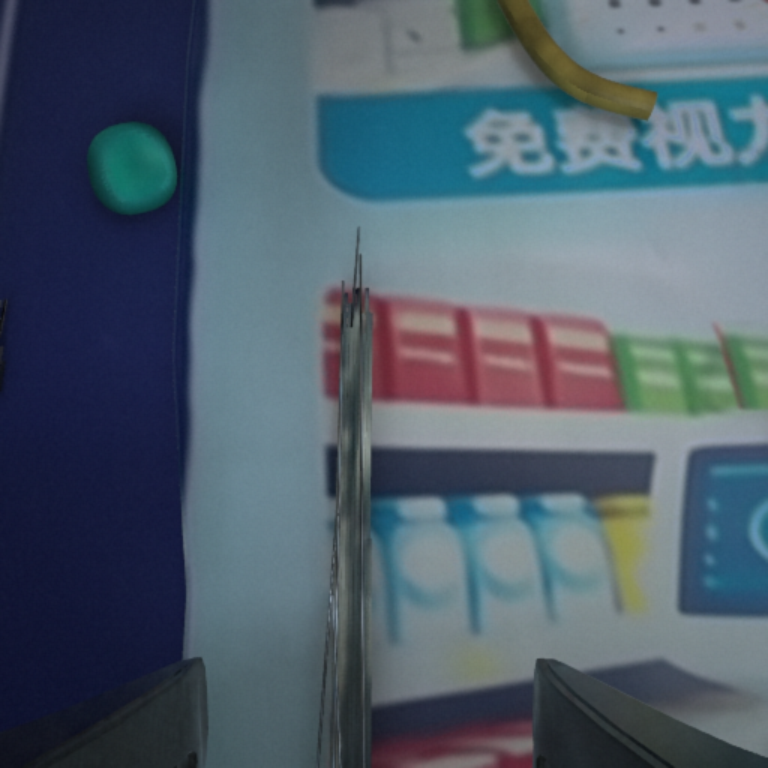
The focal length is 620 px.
1. Along the hand's up/down axis, how far is the spot at pixel (389, 156) from the gripper's pointing line?
(A) 9.8 centimetres down (B) 9.8 centimetres up
B
2. What depth would a depth sensor at the camera report for the spot at pixel (276, 756)?
(A) 3.6 centimetres (B) 14.3 centimetres (C) 1.8 centimetres (D) 7.2 centimetres
B
3. If I'm the end effector, what's the offset to the spot at pixel (606, 417) from my fingertips?
(A) 6.2 centimetres left, then 2.3 centimetres up, then 8.6 centimetres forward (B) 6.2 centimetres left, then 2.3 centimetres down, then 8.6 centimetres forward (C) 6.2 centimetres right, then 2.3 centimetres up, then 8.6 centimetres forward (D) 6.2 centimetres right, then 2.3 centimetres down, then 8.6 centimetres forward
C
4. Forward distance along the approach axis, fingertips to the spot at pixel (389, 156)?
(A) 2.6 centimetres (B) 7.3 centimetres (C) 12.2 centimetres (D) 4.4 centimetres
C
5. what correction lines the end effector up with the spot at pixel (276, 756)? horizontal and vertical
(A) 2.2 centimetres left, then 5.0 centimetres down (B) 2.2 centimetres right, then 5.0 centimetres up (C) 2.2 centimetres left, then 5.0 centimetres up (D) 2.2 centimetres right, then 5.0 centimetres down
A
6. sideways offset the spot at pixel (389, 156) vs gripper
Use centimetres.
0.4 centimetres right
